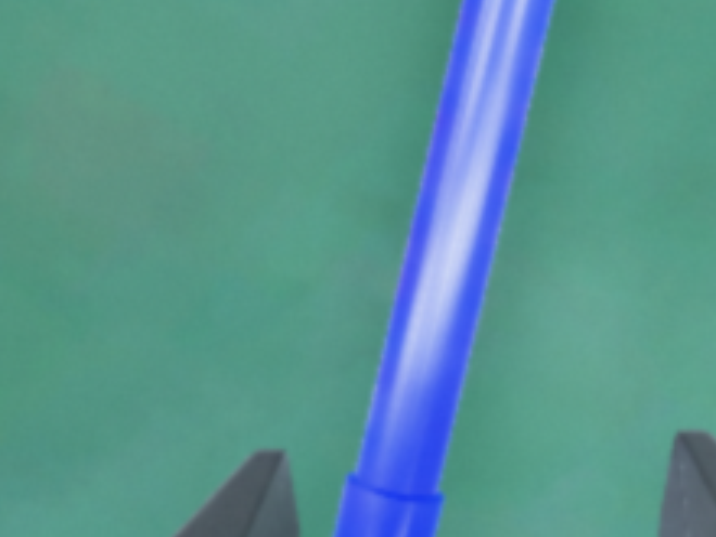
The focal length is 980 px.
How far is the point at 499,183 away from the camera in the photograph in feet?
0.38

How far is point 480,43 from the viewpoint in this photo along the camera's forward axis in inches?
4.47

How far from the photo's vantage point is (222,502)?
0.265 feet

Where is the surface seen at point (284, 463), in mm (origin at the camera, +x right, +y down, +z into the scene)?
(-7, 18, 92)

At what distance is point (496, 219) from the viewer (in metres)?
0.12

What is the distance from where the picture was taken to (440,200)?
114 millimetres

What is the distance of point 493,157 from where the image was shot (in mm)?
114

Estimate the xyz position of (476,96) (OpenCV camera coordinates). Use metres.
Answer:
(0.014, -0.019, 0.113)

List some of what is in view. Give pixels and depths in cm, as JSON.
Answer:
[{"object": "blue marker pen", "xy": [463, 245], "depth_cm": 11.4}]

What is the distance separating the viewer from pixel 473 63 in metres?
0.11

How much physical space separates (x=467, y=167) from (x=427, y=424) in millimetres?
30

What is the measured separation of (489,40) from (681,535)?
5.9 centimetres

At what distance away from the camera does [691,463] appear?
0.08 metres
